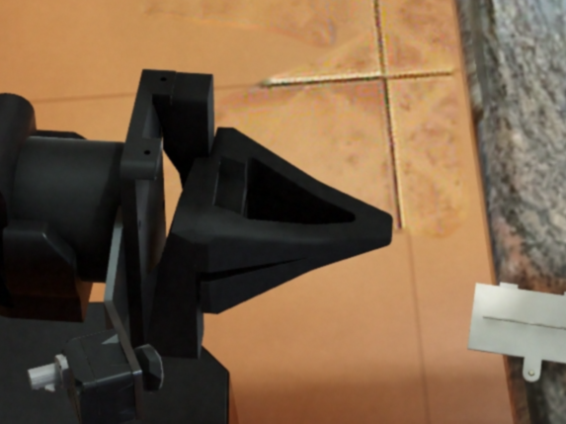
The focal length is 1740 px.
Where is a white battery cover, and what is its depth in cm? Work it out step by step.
Position in the image: (499, 312)
Endpoints: (530, 382), (541, 292)
Span in pixels = sqrt((541 - 530)^2 + (382 - 292)^2) = 91 px
True span ≈ 4.2 cm
Distance from the camera = focal length * true span / span in pixels = 1740 * 4.2 / 91 = 80.3 cm
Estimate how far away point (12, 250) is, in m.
0.67
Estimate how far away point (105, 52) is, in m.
1.83
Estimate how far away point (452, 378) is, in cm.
166.9
